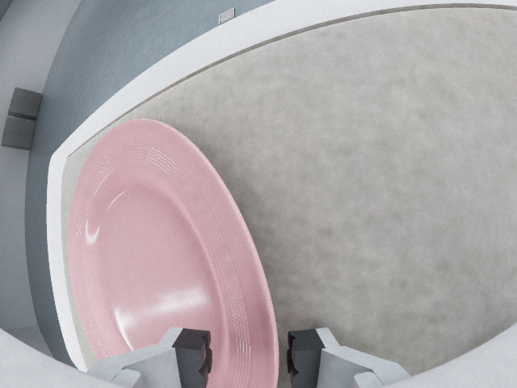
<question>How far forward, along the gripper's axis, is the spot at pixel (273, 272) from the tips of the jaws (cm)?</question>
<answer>1.1 cm</answer>
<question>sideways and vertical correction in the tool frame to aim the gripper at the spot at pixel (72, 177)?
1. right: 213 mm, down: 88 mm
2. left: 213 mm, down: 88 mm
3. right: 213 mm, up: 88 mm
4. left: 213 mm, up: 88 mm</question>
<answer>4.</answer>
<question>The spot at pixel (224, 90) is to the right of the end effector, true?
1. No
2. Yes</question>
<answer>1.</answer>
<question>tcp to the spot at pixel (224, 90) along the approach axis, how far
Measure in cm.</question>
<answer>2.5 cm</answer>
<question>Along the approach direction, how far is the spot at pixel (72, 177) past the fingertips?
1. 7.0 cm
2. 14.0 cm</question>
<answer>2.</answer>
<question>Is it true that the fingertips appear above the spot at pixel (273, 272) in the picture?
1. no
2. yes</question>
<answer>1.</answer>
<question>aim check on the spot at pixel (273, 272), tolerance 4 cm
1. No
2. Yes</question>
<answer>2.</answer>
